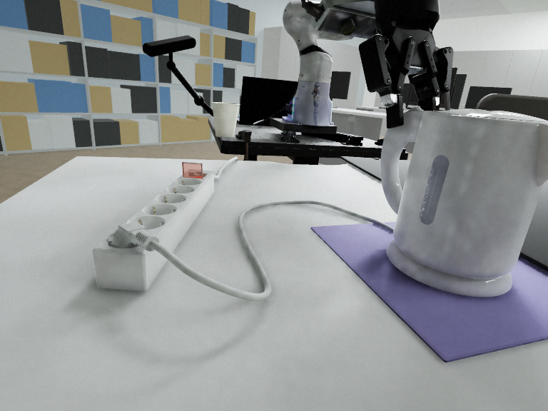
How distant is the white kettle at (440, 226) from the kettle power cord at (247, 246)? Approximately 213mm.
At what distance from the camera does the purple mat at (521, 318) appear? Close to 307mm.
Need depth of the white paper cup at (222, 125) from the camera. I'd say 1037mm.
Compare the depth of the white kettle at (440, 226) and the kettle power cord at (247, 246). Which is farther? The kettle power cord is further away.
How far back from the lens is the spot at (245, 278)? Somewhere near 341mm.
Determine whether the spot at (434, 289) is located at a distance greater than 600mm from the camera. Yes or no? no
